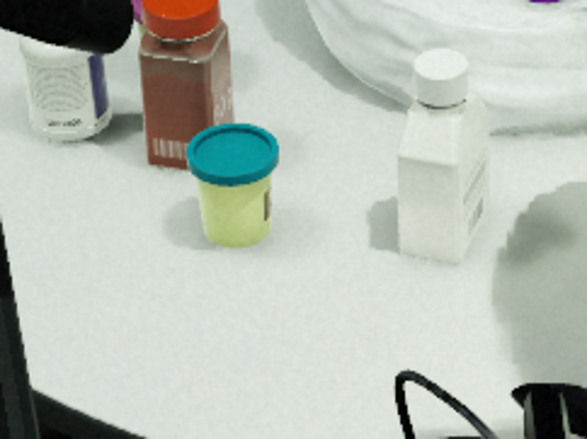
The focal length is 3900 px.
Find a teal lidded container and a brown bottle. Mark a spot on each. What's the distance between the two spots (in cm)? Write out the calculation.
Teal lidded container: pixel (226, 219), depth: about 215.3 cm
Brown bottle: pixel (183, 73), depth: about 218.5 cm
Difference across the image: about 8.5 cm
Depth difference = 218.5 - 215.3 = 3.2 cm
Straight-line distance = sqrt(difference across the image^2 + depth difference^2) = sqrt(8.5^2 + 3.2^2) = 9.1 cm
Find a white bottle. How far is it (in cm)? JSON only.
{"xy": [435, 134], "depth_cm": 212.2}
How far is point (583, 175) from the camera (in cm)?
223.2
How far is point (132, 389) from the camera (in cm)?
206.3
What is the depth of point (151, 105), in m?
2.202
